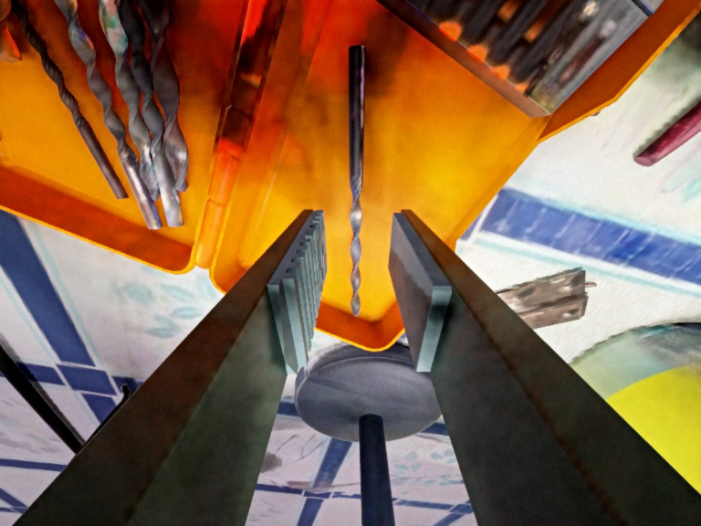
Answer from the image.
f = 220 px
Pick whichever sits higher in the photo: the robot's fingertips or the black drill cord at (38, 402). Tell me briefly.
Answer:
The robot's fingertips are higher in the photo.
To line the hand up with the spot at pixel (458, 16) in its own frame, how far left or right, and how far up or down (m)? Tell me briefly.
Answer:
Shift 0.031 m to the right and 0.067 m up.
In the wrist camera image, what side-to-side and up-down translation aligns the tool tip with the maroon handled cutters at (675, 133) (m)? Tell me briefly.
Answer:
That's 0.130 m to the right and 0.036 m up.
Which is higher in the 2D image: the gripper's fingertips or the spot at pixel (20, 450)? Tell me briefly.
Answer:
In the 2D image, the gripper's fingertips appear higher than the spot at pixel (20, 450).
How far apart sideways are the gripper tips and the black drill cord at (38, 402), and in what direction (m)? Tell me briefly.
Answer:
Roughly 0.278 m to the left.
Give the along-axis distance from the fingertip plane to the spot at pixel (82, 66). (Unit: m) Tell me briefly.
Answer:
Estimated 0.033 m.
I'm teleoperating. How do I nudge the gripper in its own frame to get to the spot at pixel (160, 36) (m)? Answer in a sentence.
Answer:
It's 0.067 m to the left, 0.064 m up and 0.026 m forward in the gripper's frame.
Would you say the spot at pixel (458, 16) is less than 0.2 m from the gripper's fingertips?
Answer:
Yes.
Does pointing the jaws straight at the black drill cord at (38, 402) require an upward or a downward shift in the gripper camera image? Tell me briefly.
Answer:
Shift down.
